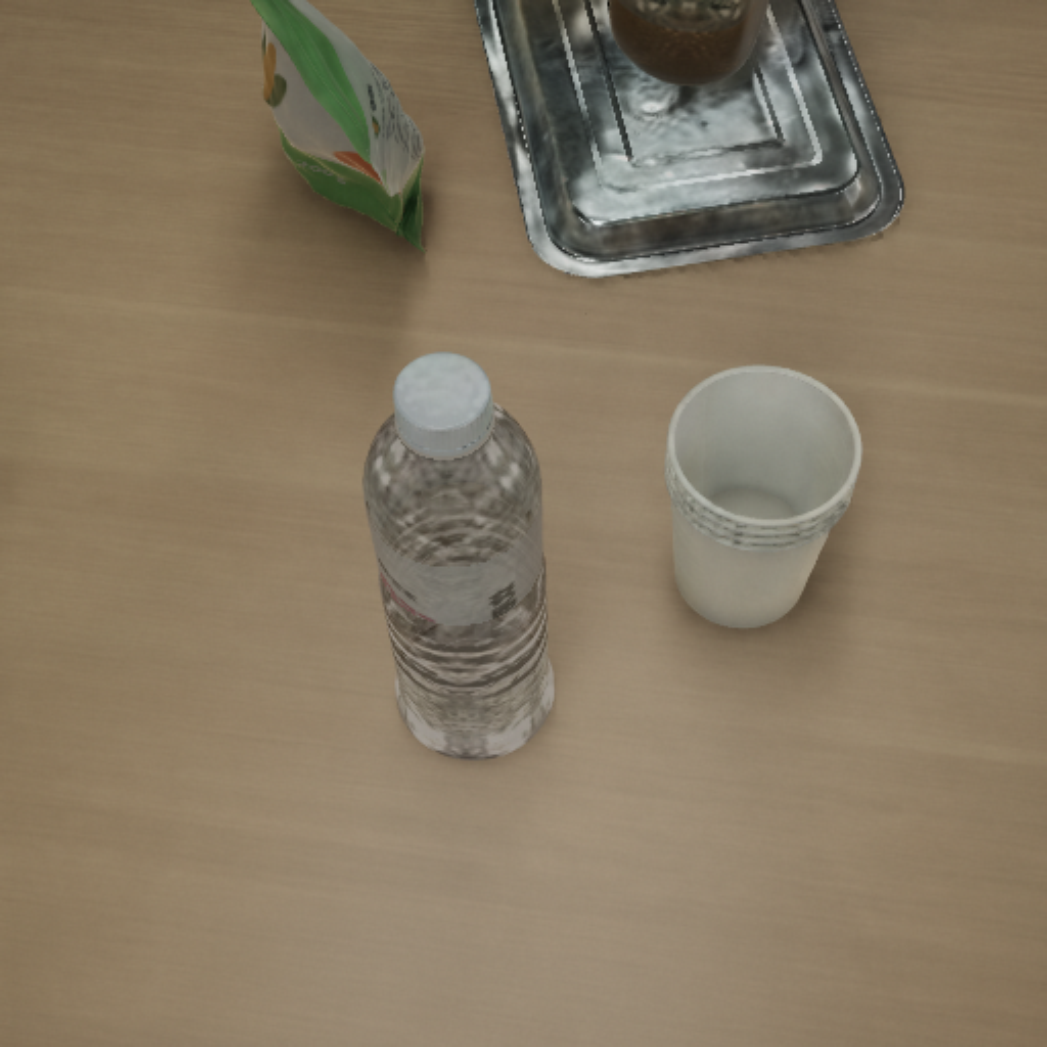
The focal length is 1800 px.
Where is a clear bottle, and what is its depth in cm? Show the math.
Location: (489, 690)
Edge pixels: (380, 592), (545, 576)
Span in pixels = √((545 - 380)² + (592 - 576)²) = 166 px
Physical span ≈ 6.0 cm
Depth = focal length · physical span / span in pixels = 1800 · 6.0 / 166 = 65.1 cm
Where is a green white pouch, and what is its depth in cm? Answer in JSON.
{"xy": [317, 68], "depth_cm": 72.5}
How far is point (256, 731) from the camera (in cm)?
74.1
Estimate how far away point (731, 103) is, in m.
0.897
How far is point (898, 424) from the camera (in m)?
0.816
